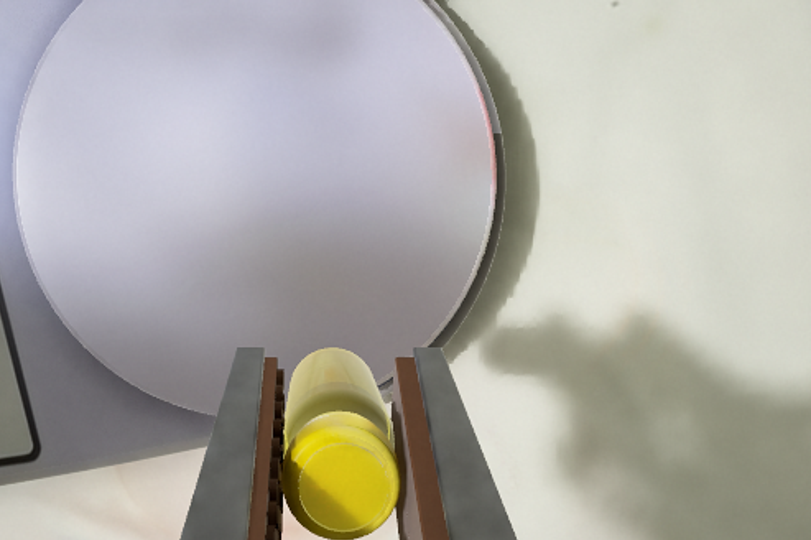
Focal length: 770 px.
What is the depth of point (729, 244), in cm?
27.0
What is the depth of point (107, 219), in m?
0.228
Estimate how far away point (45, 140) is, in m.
0.225
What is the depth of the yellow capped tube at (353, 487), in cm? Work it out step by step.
True span ≈ 1.2 cm
Edges: (299, 487), (388, 487)
Span in pixels = 388 − 299 = 89 px
Distance from the camera = focal length × true span ÷ span in pixels = 770 × 1.2 ÷ 89 = 10.4 cm
